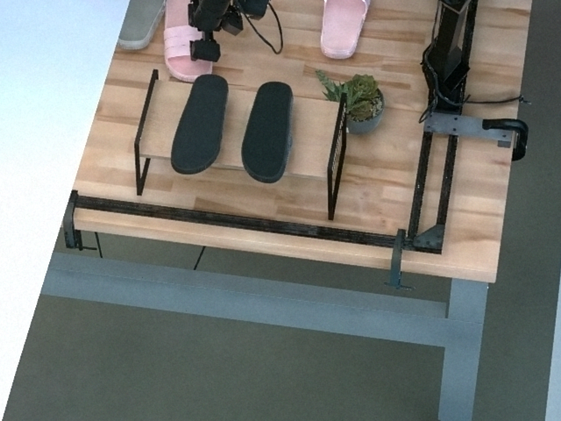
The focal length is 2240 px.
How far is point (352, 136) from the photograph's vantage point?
4.757m

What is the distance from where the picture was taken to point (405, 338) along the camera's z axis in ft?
16.054

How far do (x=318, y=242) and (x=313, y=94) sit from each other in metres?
0.390

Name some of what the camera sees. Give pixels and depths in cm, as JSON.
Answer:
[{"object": "pink slide", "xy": [340, 34], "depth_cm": 489.4}, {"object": "wooden shelf", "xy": [309, 152], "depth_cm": 454.8}, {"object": "black slide", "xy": [266, 167], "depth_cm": 445.4}]

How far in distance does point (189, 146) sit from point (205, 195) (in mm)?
213

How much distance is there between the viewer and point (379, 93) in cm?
475.5

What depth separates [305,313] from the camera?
487.5cm

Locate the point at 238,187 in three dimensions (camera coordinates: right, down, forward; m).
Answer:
(-0.087, -0.048, 4.680)

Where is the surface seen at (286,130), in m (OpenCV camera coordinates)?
(0.011, -0.161, 4.493)

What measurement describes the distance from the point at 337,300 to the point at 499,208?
1.414 feet

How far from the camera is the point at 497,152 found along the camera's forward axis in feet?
15.519

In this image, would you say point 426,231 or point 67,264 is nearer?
point 426,231

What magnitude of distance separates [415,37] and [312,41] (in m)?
0.227

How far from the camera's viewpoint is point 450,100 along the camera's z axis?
4732 millimetres

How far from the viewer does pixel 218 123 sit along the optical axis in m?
4.511

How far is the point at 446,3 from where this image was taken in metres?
4.481

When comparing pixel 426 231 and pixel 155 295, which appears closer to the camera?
pixel 426 231
